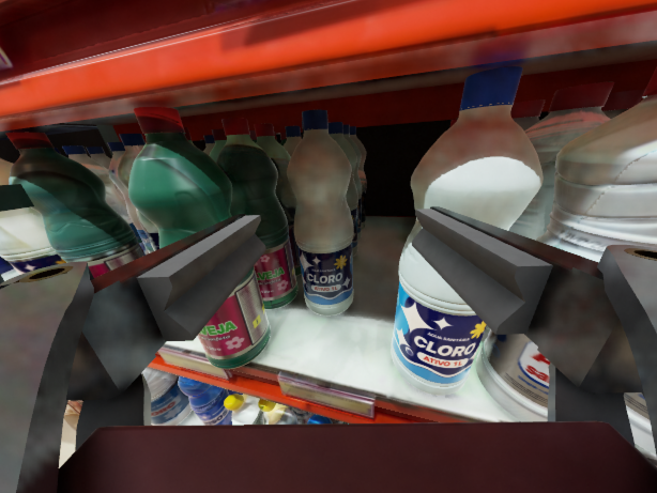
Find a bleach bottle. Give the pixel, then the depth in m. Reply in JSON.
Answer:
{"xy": [311, 169], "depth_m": 0.205}

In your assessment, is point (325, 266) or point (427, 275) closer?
point (427, 275)

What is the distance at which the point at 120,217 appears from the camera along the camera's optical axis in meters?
0.305

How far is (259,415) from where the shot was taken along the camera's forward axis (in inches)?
18.18

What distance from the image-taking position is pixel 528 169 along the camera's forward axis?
0.107 meters

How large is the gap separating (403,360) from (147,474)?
22.6cm

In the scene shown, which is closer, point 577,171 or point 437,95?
point 577,171

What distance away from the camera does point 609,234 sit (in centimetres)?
11.2

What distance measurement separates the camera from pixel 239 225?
0.088 meters

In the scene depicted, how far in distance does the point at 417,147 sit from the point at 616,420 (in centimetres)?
64.0

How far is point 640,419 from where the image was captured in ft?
0.492

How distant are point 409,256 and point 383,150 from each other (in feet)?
1.706

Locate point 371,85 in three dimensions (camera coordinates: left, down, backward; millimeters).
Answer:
(-93, -337, -421)

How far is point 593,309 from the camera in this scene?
0.036 meters

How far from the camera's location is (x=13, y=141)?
23.2cm

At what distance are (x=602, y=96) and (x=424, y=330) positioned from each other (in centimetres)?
21.9

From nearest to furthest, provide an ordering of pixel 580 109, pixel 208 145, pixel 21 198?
pixel 580 109
pixel 21 198
pixel 208 145

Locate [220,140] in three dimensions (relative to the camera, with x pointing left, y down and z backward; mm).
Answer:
(175, -175, -341)
